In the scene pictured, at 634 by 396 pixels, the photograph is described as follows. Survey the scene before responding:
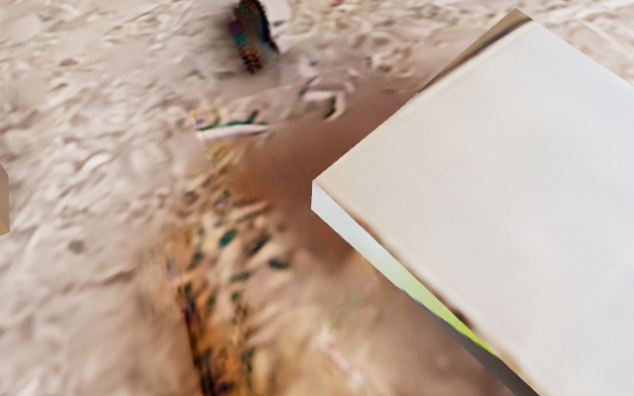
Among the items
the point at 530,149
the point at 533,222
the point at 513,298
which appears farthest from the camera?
the point at 530,149

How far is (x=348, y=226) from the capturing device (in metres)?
0.28

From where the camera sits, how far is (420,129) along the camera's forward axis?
0.991 ft

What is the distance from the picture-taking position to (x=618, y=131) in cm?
31.4

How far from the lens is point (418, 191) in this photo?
0.924 feet

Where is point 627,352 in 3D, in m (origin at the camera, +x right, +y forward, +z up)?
(0.125, 0.248, -0.062)

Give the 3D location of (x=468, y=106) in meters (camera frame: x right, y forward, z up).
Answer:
(0.077, 0.314, 0.047)

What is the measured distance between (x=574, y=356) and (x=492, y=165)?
9.4 cm

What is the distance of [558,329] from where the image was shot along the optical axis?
251 millimetres

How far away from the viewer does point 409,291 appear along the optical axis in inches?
10.68

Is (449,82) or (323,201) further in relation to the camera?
(449,82)

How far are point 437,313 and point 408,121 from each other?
97mm

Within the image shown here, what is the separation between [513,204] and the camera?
0.28 metres

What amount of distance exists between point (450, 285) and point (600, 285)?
2.62 inches

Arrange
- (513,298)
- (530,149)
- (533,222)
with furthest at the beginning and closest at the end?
1. (530,149)
2. (533,222)
3. (513,298)

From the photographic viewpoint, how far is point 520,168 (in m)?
0.29

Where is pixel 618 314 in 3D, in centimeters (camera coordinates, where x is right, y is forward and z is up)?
(12.6, 25.8, -4.9)

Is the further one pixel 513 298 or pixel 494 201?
pixel 494 201

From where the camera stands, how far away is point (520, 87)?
0.33 meters

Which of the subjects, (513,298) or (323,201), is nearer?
(513,298)

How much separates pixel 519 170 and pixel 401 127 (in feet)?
0.20

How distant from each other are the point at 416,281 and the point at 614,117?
14.9 cm
